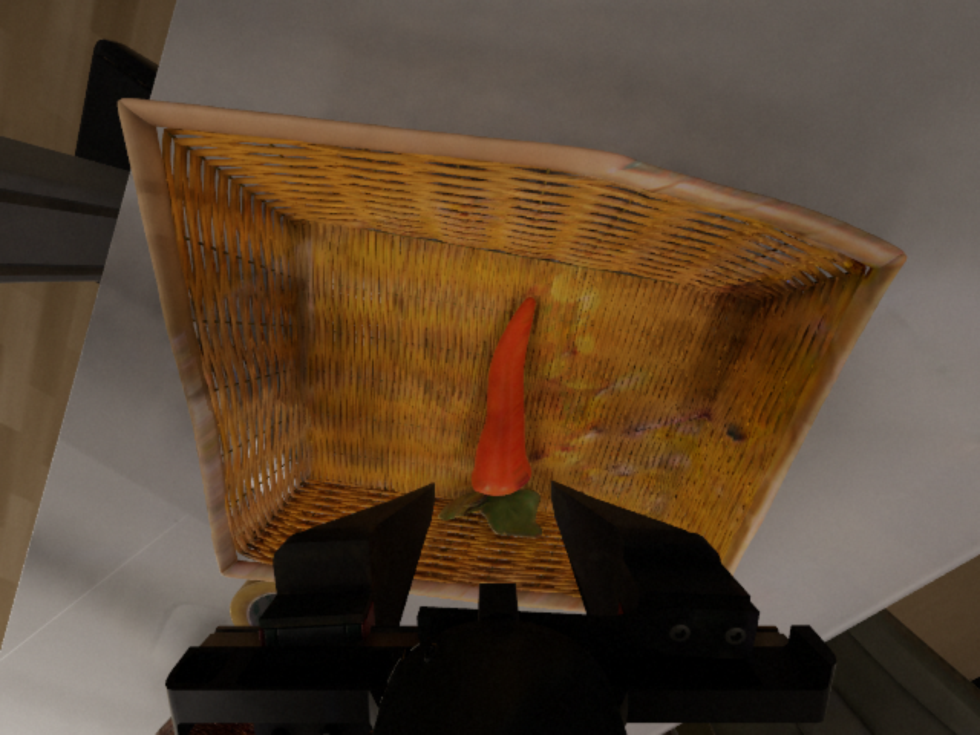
Measure how far the orange carrot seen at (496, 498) sits above or below the gripper's centerline in the wrist view.
52mm down

The yellow basket seen at (424, 317) left of the gripper? Yes or no?
Yes

Do the fingers need to come up or go down in the wrist cam's view to aim at the yellow basket seen at (424, 317)?
Up

Do you need to move left to be aligned with pixel (519, 503)? Yes or no?
No

How far is pixel (493, 293) from the end of the gripper fingers?
134mm

What is the distance between the camera and the yellow basket seen at (424, 317)?
224mm

Is the gap between the fingertips and pixel (450, 565) smaller than 240mm? Yes or no?
Yes

Give the lateral move that would center the gripper on the orange carrot.
4mm right

